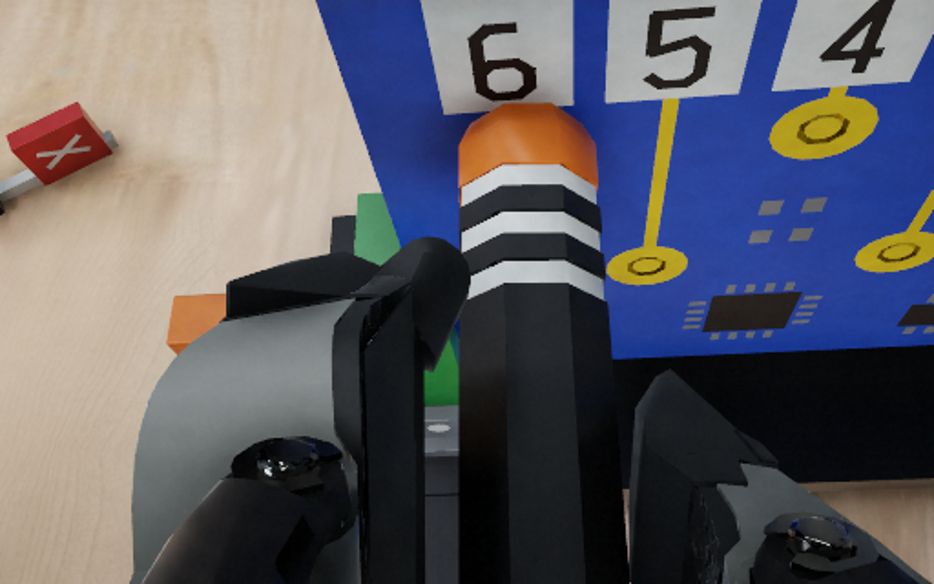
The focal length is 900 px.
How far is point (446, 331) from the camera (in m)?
0.105
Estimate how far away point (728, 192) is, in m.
0.167
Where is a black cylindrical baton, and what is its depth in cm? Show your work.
Location: (548, 254)
Edges: (459, 343), (611, 343)
Apparent size = 611 - 459 = 152 px
Physical size ≈ 2.2 cm
Depth = focal length * physical size / apparent size = 900 * 2.2 / 152 = 13.0 cm
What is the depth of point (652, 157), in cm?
15.7
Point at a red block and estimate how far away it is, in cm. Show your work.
Location: (72, 139)
Edges: (29, 124), (59, 178)
Apparent size = sqrt((59 - 29)^2 + (178 - 124)^2) = 62 px
Physical size ≈ 2.3 cm
Depth = focal length * physical size / apparent size = 900 * 2.3 / 62 = 33.4 cm
